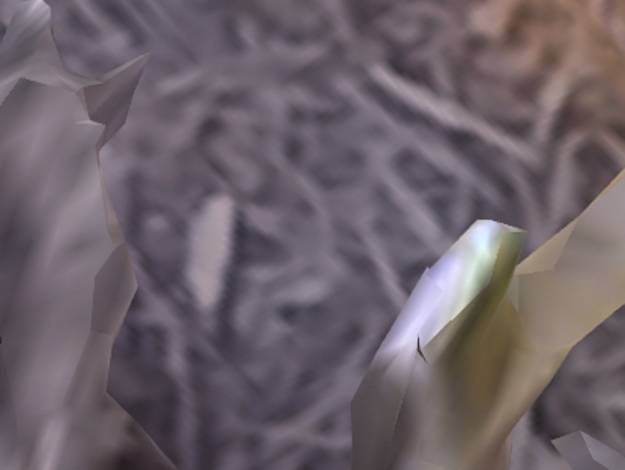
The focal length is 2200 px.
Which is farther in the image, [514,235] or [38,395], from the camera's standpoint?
[38,395]

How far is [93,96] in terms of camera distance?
0.437m

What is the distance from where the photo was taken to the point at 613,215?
314mm

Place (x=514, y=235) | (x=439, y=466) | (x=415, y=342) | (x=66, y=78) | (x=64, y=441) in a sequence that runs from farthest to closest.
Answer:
(x=66, y=78)
(x=64, y=441)
(x=439, y=466)
(x=415, y=342)
(x=514, y=235)

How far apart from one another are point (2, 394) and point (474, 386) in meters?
0.118

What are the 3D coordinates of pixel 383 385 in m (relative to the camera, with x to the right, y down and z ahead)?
(0.011, 0.024, 0.352)

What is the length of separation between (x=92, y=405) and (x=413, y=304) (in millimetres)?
81

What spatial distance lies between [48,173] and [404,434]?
10.5cm

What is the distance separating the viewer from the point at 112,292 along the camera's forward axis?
0.399m

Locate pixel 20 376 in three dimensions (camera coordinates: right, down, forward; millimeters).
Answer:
(-55, 26, 415)

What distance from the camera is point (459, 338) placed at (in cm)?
32.2

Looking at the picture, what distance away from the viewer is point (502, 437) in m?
0.349

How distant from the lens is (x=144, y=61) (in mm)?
452

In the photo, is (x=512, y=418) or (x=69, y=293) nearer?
(x=512, y=418)

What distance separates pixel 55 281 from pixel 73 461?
0.115 ft

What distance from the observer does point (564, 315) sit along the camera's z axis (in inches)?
12.90

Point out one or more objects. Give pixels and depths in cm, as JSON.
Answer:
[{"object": "stalk stub", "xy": [467, 339], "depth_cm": 32.3}]

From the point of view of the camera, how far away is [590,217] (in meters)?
0.317
